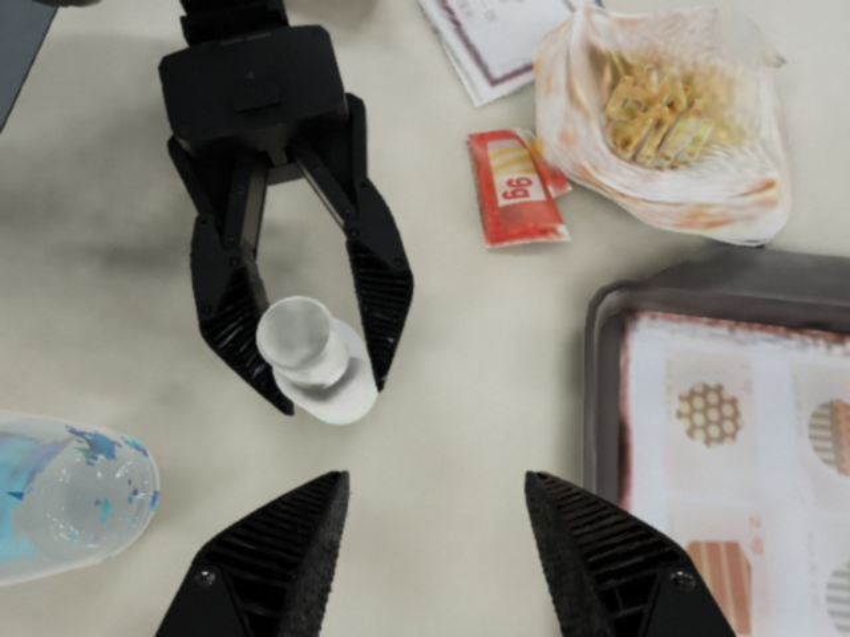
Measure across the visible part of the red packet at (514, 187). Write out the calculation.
Physical span ≈ 6.0 cm
Edges: (475, 193), (568, 181)
Apparent span = √((568 − 475)² + (193 − 181)²) = 94 px
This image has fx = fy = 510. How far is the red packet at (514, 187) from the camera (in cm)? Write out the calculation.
Distance from the camera = focal length × physical span / apparent span = 510 × 6.0 / 94 = 32.6 cm
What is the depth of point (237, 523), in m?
0.131
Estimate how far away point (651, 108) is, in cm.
30.9
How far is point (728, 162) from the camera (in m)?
0.283
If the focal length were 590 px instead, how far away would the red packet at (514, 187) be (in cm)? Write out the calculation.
Distance from the camera = focal length × physical span / apparent span = 590 × 6.0 / 94 = 37.7 cm
